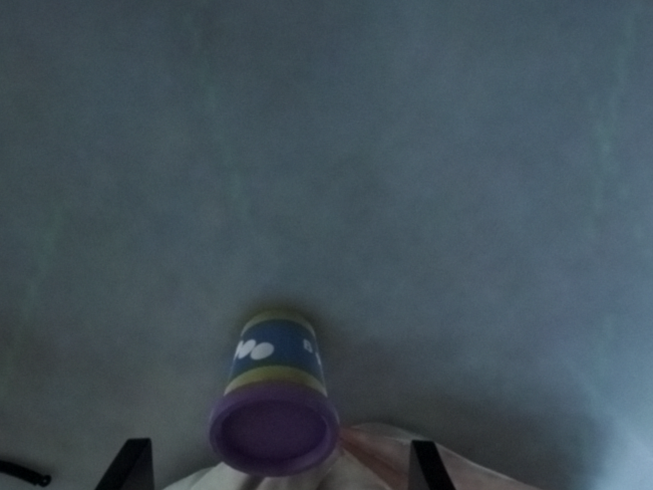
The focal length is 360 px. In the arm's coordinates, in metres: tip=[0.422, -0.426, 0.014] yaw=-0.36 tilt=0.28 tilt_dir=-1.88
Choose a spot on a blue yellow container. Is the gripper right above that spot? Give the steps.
Blue yellow container: at (294, 344)
Spot straight below the gripper: (283, 401)
Offset right in the picture: about 0.005 m
Offset up in the picture: about 0.005 m
Picture right, in the arm's axes = (cos(yaw), sin(yaw)) = (cos(-0.36), sin(-0.36)) = (0.936, -0.352)
Picture up, in the arm's axes = (-sin(yaw), cos(yaw)) = (0.352, 0.936)
Move = offset right * picture right + offset up * picture up = 0.005 * (0.936, -0.352) + 0.005 * (0.352, 0.936) = (0.006, 0.003) m
Target = tip + move = (0.422, -0.426) + (0.006, 0.003) = (0.428, -0.423) m
Length of the move = sqrt(0.006^2 + 0.003^2) = 0.007 m
Lined up (within 0.02 m)? 0.007 < 0.02, so yes
